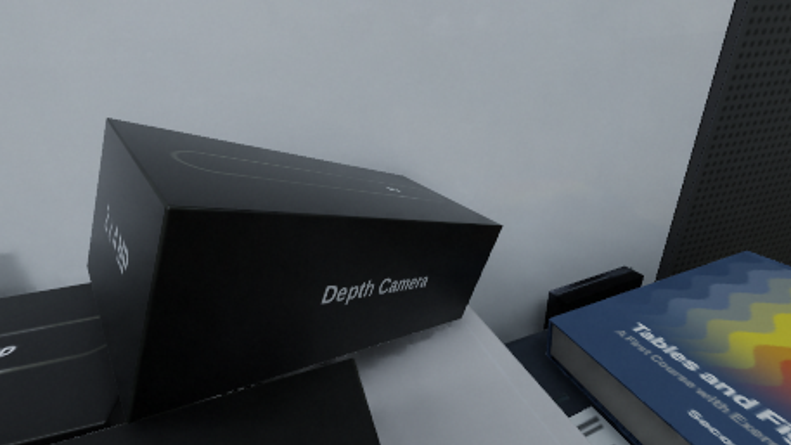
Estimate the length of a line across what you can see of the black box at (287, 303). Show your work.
Actual size ≈ 17.3 cm
Edges: (86, 264), (424, 330)
Size in pixels = √((424 - 86)² + (330 - 264)²) = 344 px
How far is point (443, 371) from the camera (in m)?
0.22
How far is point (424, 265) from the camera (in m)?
0.19
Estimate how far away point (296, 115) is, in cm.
27.1
